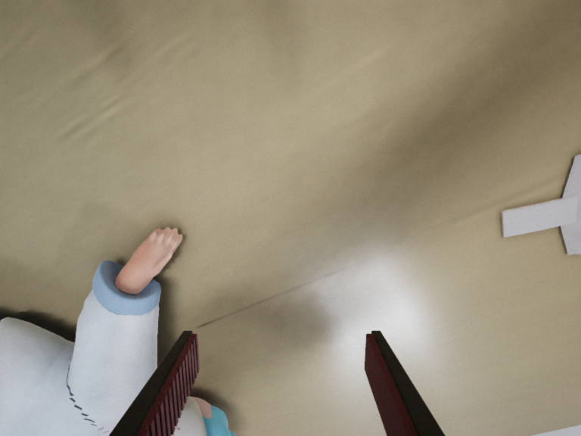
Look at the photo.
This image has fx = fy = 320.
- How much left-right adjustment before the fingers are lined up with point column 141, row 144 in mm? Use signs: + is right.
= -101
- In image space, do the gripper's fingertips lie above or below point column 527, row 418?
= above
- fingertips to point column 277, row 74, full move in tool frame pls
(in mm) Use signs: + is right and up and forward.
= [-4, 150, 53]
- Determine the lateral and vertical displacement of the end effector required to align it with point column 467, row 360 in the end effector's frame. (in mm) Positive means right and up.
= [201, -125]
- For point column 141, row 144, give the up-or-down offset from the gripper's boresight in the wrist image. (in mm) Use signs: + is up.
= 107
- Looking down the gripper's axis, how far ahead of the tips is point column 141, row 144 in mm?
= 69
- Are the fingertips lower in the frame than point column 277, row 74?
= yes
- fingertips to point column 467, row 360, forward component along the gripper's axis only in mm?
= 150
